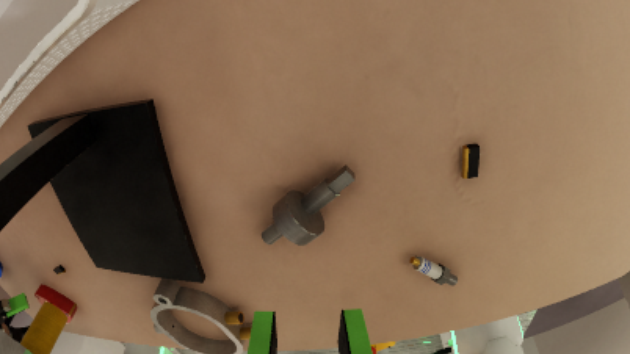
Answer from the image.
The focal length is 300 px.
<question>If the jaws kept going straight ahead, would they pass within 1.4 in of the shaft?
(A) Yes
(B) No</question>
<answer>A</answer>
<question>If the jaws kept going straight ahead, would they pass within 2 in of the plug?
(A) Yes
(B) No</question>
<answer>B</answer>
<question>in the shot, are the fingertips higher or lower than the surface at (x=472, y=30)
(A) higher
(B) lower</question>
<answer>B</answer>
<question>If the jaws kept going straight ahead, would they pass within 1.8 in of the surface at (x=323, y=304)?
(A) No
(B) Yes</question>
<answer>A</answer>
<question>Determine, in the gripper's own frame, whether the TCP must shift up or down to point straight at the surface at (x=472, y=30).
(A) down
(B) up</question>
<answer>B</answer>
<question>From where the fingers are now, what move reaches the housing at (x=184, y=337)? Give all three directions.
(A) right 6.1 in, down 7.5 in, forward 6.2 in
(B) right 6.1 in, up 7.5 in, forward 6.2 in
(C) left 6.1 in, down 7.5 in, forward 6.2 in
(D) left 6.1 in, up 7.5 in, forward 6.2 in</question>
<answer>C</answer>
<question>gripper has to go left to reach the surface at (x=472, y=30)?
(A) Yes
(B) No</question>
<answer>B</answer>
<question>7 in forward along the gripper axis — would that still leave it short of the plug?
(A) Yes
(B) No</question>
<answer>B</answer>
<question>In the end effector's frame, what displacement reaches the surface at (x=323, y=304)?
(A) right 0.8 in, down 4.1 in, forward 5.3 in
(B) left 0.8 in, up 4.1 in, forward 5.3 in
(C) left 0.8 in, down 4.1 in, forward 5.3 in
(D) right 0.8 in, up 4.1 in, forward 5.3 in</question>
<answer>A</answer>
